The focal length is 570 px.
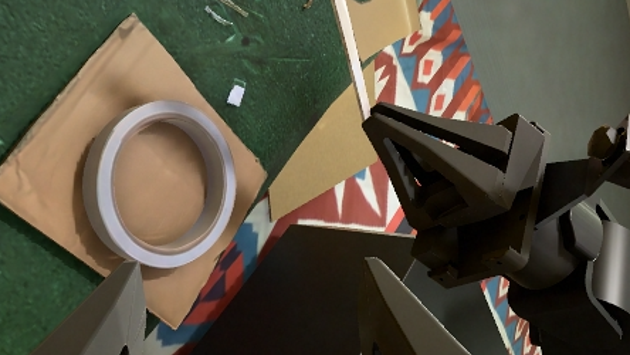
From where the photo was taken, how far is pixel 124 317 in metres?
0.09

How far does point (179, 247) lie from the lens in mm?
336

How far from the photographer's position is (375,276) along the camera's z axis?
3.93 inches

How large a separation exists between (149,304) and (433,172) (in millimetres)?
193

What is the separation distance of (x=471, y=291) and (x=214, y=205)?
47.7 cm

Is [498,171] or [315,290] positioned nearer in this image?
[498,171]

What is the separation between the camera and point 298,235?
2.514 feet

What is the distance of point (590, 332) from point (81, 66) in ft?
1.10

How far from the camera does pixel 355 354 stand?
22.50 inches

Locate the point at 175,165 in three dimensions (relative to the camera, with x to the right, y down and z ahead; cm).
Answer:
(-8.7, -0.8, 35.2)

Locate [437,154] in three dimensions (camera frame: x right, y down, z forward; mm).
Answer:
(67, -13, 324)

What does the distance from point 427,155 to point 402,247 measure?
13.82 inches

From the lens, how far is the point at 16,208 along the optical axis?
0.28 m

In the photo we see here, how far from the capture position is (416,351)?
78 millimetres

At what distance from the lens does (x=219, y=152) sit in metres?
0.36

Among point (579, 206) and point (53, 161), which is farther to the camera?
point (579, 206)

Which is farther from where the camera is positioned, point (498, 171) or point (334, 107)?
point (334, 107)
